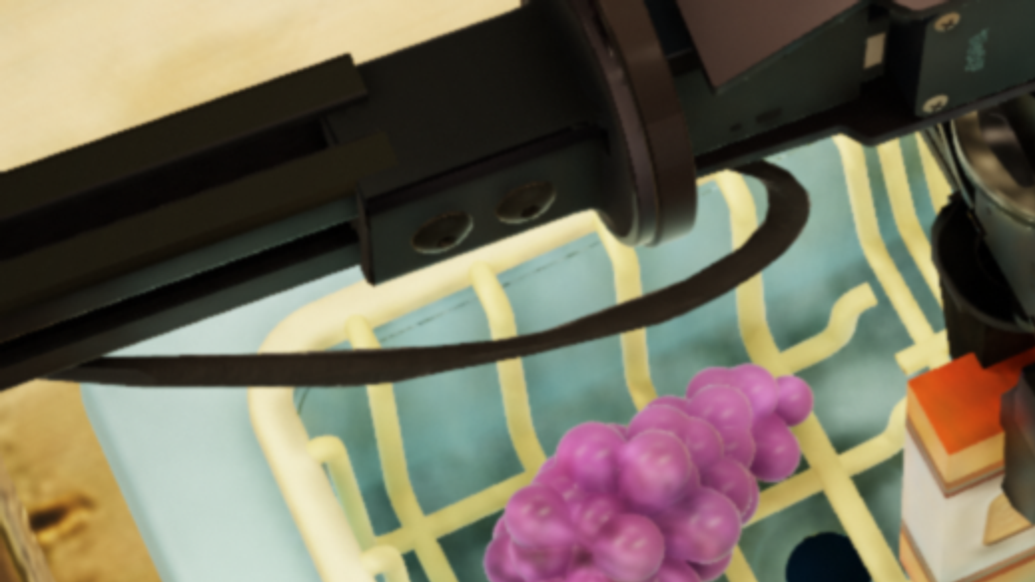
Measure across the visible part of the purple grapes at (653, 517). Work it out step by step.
True size ~ 3.9 cm
Endpoints: (556, 453), (727, 566)
Size in pixels = sqrt((727 - 556)**2 + (566 - 453)**2) = 205 px
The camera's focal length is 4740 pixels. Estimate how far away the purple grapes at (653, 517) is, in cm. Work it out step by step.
Depth = focal length * true size / size in pixels = 4740 * 3.9 / 205 = 90.2 cm
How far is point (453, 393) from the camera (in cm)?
89.2
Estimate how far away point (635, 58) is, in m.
0.637
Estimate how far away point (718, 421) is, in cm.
87.4
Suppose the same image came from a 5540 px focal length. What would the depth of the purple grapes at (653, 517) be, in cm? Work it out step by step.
Depth = focal length * true size / size in pixels = 5540 * 3.9 / 205 = 105.4 cm
